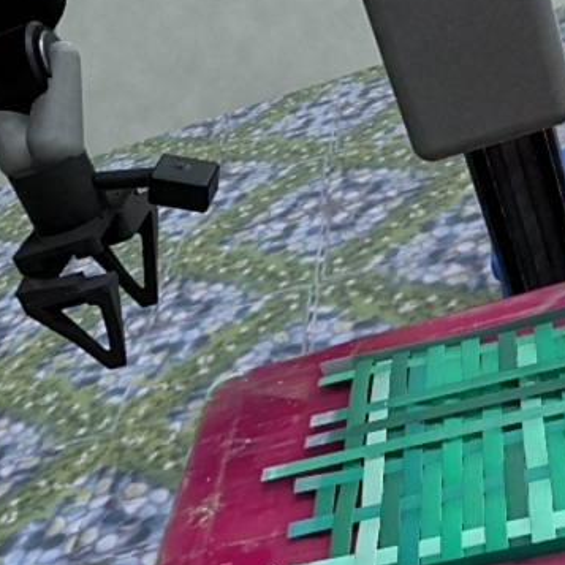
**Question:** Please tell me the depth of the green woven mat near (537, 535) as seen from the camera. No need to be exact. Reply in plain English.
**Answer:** Relative to the camera, the green woven mat near (537, 535) sits at a depth of 73 cm.

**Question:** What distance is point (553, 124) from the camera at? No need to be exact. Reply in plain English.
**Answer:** The range from the camera to point (553, 124) is 113 cm.

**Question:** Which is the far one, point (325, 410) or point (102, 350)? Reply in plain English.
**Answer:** Of point (325, 410) and point (102, 350), the more remote from the camera is point (325, 410).

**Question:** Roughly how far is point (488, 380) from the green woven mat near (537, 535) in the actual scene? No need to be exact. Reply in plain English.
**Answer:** Point (488, 380) and the green woven mat near (537, 535) are 20 cm apart.

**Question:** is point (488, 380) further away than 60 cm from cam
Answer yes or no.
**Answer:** yes

